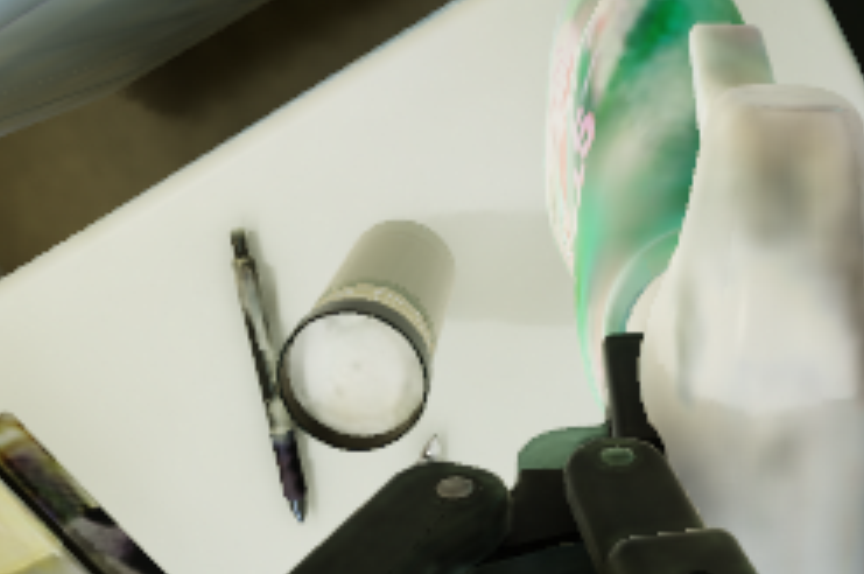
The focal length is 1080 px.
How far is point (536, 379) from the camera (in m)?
0.494
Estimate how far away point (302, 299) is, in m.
0.477
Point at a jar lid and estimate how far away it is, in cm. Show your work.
Position in the image: (323, 369)
Opposite edges: (287, 340), (424, 409)
Size in pixels = sqrt((424 - 287)^2 + (409 - 340)^2) = 153 px
Real size: about 5.2 cm
Distance from the camera = focal length * real size / size in pixels = 1080 * 5.2 / 153 = 36.7 cm
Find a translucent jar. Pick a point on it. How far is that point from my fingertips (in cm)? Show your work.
Where the fingertips would meet: pixel (741, 389), depth: about 17.1 cm
Translucent jar: pixel (404, 281), depth: about 39.2 cm
Forward = object depth - fingertip depth = 39.2 - 17.1 = 22.1 cm
Right of the fingertips: about -9.2 cm
Down from the fingertips: about -2.3 cm
Distance = sqrt(forward^2 + right^2 + down^2) = sqrt(22.1^2 + (-9.2)^2 + (-2.3)^2) = 24.0 cm
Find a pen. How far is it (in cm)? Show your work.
Position in the image: (264, 337)
Opposite edges: (235, 227), (302, 524)
Size in pixels = sqrt((302 - 235)^2 + (524 - 227)^2) = 304 px
Real size: about 14.2 cm
Distance from the camera = focal length * real size / size in pixels = 1080 * 14.2 / 304 = 50.4 cm
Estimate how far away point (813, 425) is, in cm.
12.2
